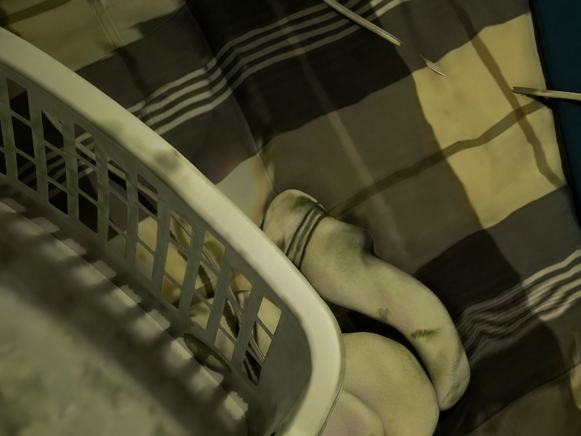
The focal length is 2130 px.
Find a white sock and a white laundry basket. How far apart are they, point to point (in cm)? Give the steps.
White sock: pixel (332, 263), depth ≈ 180.7 cm
White laundry basket: pixel (54, 304), depth ≈ 185.2 cm
Difference across the image ≈ 24.4 cm
Depth difference = 185.2 - 180.7 = 4.5 cm
Distance = √(difference across the image² + depth difference²) = √(24.4² + 4.5²) = 24.8 cm
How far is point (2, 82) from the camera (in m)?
1.690
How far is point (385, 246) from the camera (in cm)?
183.2
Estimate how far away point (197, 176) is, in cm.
162.5
